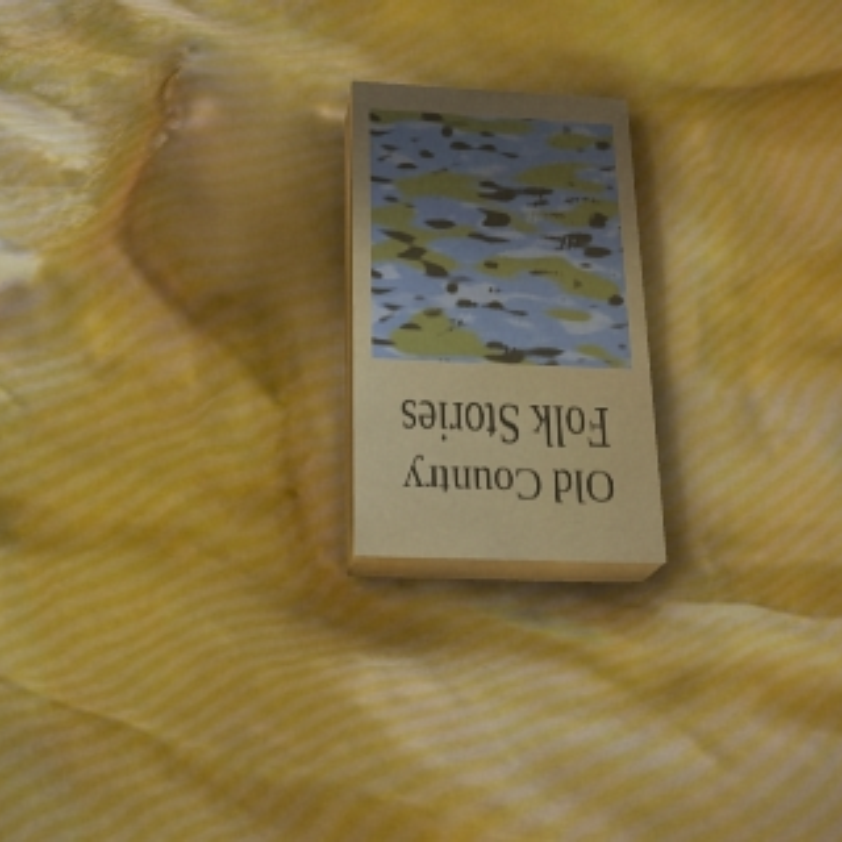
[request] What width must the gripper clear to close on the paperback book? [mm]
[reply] 118mm
